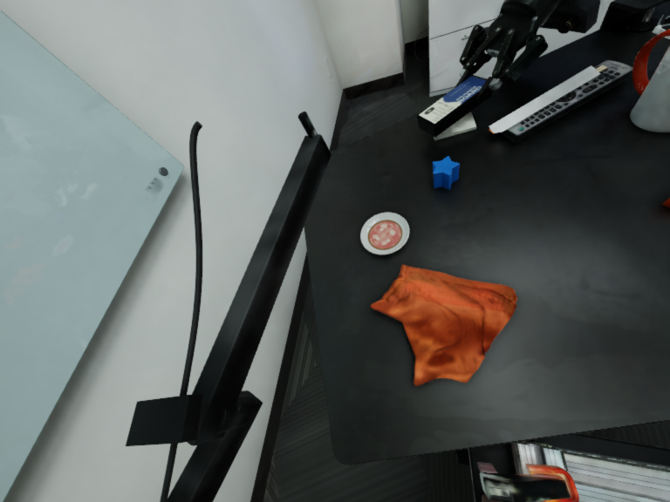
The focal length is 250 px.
Prompt: How much extra distance from the camera does point (x=378, y=206) have compared with the orange cloth at (x=456, y=349) (centimeters)? Leave out the unit.
Response: 16.7

Prompt: How much extra distance from the camera does point (x=189, y=12) have compared with the small dish at (x=374, y=232) (centimeters)? Leave out the unit.
Response: 30.7

Prompt: camera to point (x=182, y=420) distance pls
Answer in centimeters. Leave out the unit.
Response: 13.8

Prompt: How far into the scene is the long white strip at (x=532, y=107), counting from the camera (centimeters)? Leave out the unit.
Response: 42.9

Prompt: Please verify whether the lens is less than 20 centimetres from the whiteboard eraser box at (x=440, y=123). Write 1 for yes and 0 for no.
Response: 0

Prompt: How far away does point (x=324, y=263) sit from the point where this was shot (centimeters)? Leave out the unit.
Response: 47.3

Prompt: If you measured straight from the whiteboard eraser box at (x=440, y=123) to the orange cloth at (x=456, y=349) with a ruler, what would you get (centimeters)? Leave out the unit.
Response: 39.3

